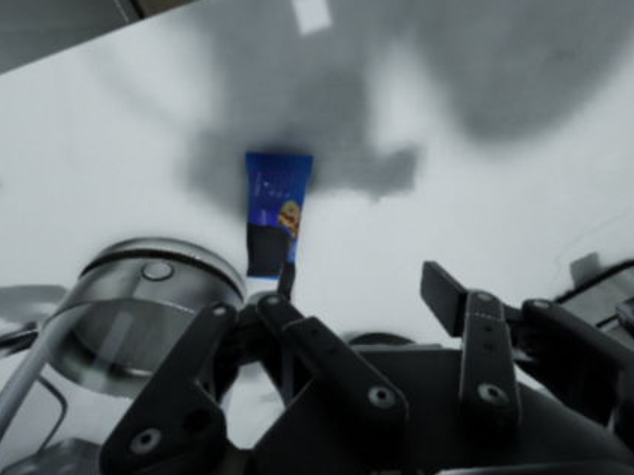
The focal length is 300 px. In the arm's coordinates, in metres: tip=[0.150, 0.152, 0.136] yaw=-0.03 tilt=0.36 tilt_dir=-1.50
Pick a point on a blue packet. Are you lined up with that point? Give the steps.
Blue packet: at (273, 248)
Where the gripper would land: (335, 188)
Gap right in the image ≈ -0.053 m
Gap up in the image ≈ -0.054 m
Image right, in the arm's axes = (cos(yaw), sin(yaw)) = (cos(-0.03), sin(-0.03)) = (1.000, -0.030)
Image up, in the arm's axes = (-sin(yaw), cos(yaw)) = (0.030, 1.000)
Move = gap right × image right + gap up × image up = -0.053 × (1.000, -0.030) + (-0.054) × (0.030, 1.000) = (-0.055, -0.052) m
Goal = tip + move = (0.150, 0.152) + (-0.055, -0.052) = (0.095, 0.100) m
Distance to move = √((-0.055)² + (-0.052)²) = 0.076 m
Lined up (within 0.02 m)? 0.076 ≥ 0.02, so no
